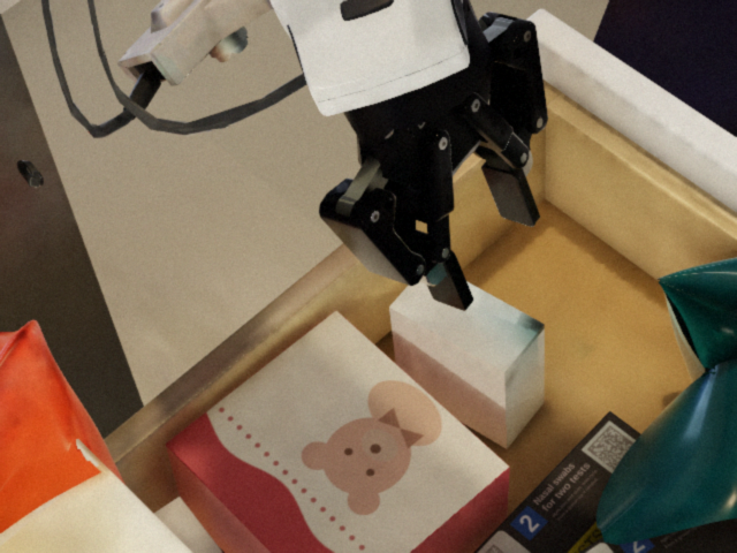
quick q: the spot at pixel (610, 272) under 60 inches from the cam?
A: No
B: Yes
=> B
How far is the spot at pixel (266, 222) from me, looking through this camera?
A: 78 inches
B: 145 inches
=> A
How far off is the spot at pixel (623, 134) from whoever took this picture?
A: 39 inches
B: 18 inches
=> A
Please compute the straight-line distance between the spot at pixel (266, 222) and the spot at pixel (62, 164).
A: 10 inches
B: 19 inches
=> A
What's the distance to the spot at pixel (340, 25) from the camera position?
A: 16 inches
B: 48 inches
C: 28 inches
=> C
Guess how far the spot at pixel (264, 175) is from the lens.
A: 148 inches
B: 80 inches
=> B
Give the range difference of the spot at pixel (62, 164) relative to the spot at pixel (152, 547).
A: 150 inches
B: 52 inches
C: 88 inches
=> B
how far away is the spot at pixel (264, 175) from the spot at pixel (340, 25)
A: 19 inches
B: 86 inches
C: 52 inches
D: 31 inches
=> C
